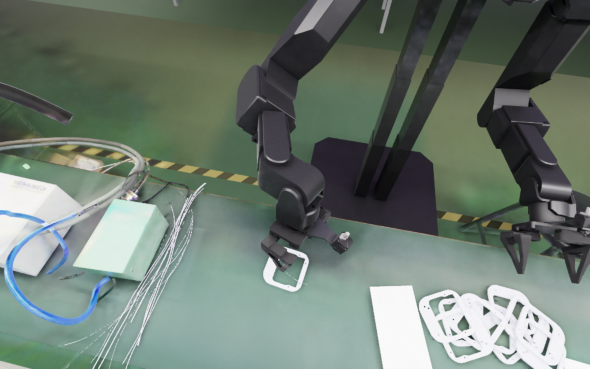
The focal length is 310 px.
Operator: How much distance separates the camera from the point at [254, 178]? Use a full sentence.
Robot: The point at [254, 178] sits 175.2 cm from the camera.
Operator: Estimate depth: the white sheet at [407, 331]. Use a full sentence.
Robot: The white sheet at [407, 331] is at a depth of 60.0 cm.
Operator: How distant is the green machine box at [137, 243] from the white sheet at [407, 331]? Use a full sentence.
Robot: The actual distance between the white sheet at [407, 331] and the green machine box at [137, 243] is close to 55.2 cm.
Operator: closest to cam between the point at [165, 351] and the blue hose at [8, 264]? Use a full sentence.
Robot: Looking at the point at [165, 351] and the blue hose at [8, 264], what sits nearer the lens is the blue hose at [8, 264].
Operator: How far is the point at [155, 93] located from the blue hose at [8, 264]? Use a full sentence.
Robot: From the point at [155, 93] to the blue hose at [8, 264] it is 189.2 cm.
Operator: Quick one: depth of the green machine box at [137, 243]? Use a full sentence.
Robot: The green machine box at [137, 243] lies at roughly 59.1 cm from the camera.
